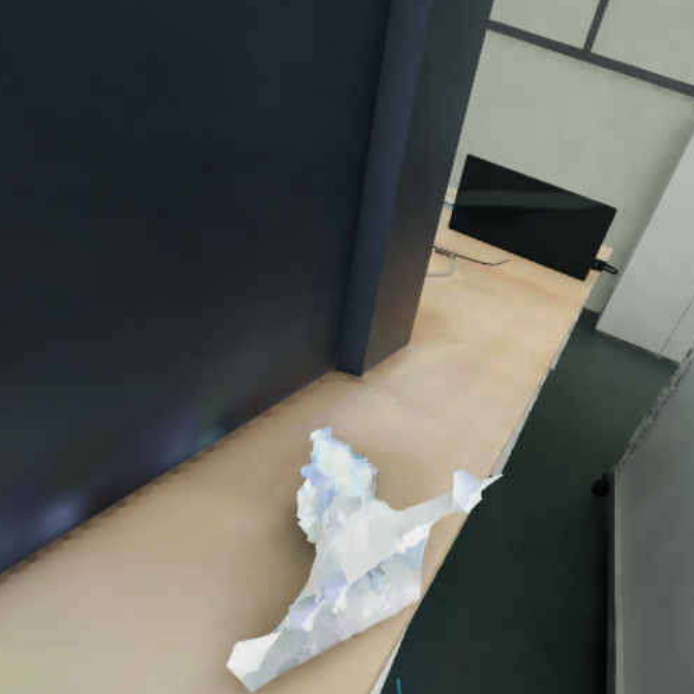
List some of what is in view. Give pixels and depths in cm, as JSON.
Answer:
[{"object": "tissue", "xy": [365, 550], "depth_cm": 10.2}]

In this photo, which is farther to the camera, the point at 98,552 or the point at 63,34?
the point at 98,552

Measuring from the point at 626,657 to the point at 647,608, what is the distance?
0.366 feet

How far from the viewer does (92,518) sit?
0.17m

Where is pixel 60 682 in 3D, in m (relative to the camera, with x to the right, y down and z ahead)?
(-0.073, 0.094, 0.121)

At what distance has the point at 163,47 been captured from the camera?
0.487 ft

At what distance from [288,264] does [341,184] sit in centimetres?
5.2

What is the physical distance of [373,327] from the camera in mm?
288

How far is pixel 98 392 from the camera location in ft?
0.52

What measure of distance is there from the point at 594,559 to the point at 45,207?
142.3cm

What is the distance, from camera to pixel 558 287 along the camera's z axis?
2.570 feet

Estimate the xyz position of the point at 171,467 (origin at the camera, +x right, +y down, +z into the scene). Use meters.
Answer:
(-0.065, 0.057, 0.195)

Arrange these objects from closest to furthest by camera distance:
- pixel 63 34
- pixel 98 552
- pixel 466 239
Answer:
pixel 63 34
pixel 98 552
pixel 466 239

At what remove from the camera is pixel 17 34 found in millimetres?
123

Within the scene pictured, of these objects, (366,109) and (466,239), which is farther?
(466,239)

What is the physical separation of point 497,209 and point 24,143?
1.01 m

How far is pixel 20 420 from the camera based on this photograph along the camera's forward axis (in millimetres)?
141

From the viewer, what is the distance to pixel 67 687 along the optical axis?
119 mm
